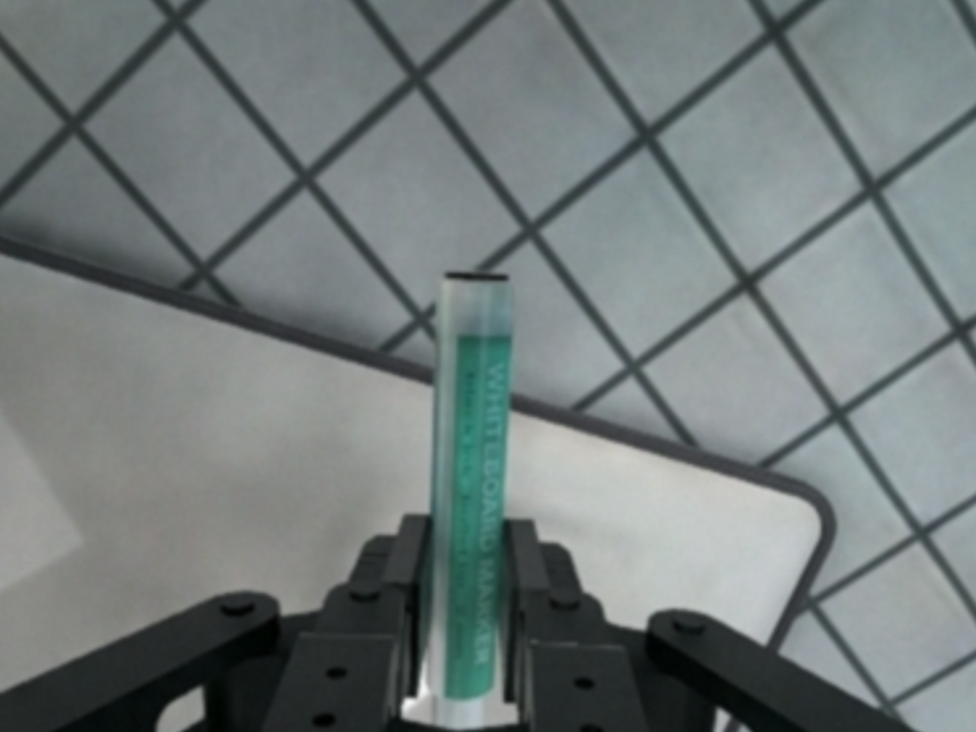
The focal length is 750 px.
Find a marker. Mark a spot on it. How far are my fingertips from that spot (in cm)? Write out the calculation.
Where the fingertips would meet: at (466, 572), depth ≈ 15.6 cm
Marker: at (460, 358), depth ≈ 13.9 cm
Forward = object depth - fingertip depth = 13.9 - 15.6 = -1.7 cm
Right of the fingertips ≈ -0.1 cm
Down from the fingertips ≈ -4.2 cm
Straight-line distance = sqrt(forward^2 + right^2 + down^2) = sqrt((-1.7)^2 + (-0.1)^2 + (-4.2)^2) = 4.5 cm
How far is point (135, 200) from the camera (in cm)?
19.9
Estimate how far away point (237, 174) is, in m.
0.196
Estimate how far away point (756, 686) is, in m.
0.097
